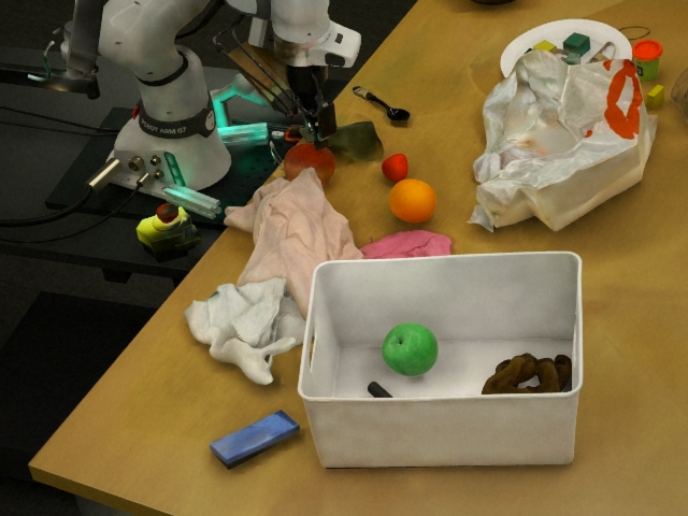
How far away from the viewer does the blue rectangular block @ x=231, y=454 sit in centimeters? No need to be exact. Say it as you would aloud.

two hundred sixty-three centimetres

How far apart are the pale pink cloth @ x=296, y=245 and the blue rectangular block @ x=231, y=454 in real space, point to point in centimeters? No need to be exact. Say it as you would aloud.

thirty-nine centimetres

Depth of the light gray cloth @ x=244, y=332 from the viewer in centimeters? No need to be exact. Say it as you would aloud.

two hundred seventy-nine centimetres

